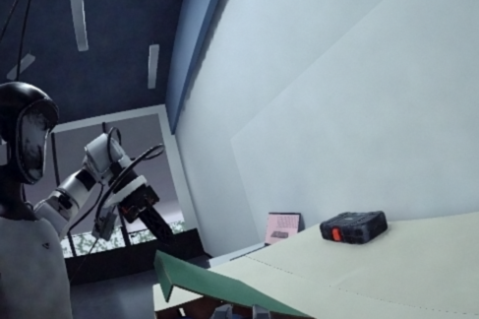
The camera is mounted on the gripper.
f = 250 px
### Must the jaws be moved left so they line up with the point at (3, 179)?
yes

### What three-part shift, in the hand's frame, reaches the point at (40, 121), in cm?
left by 30.4 centimetres; up by 15.1 centimetres; forward by 11.9 centimetres

### Across and up/down, how far is the point at (34, 169) from where the TCP is pointing, in cm?
left by 29.4 centimetres; up by 8.1 centimetres

### If the hand keeps moving straight where it points, how far until the fingertips are level with the point at (3, 179), in cm?
6.4 centimetres

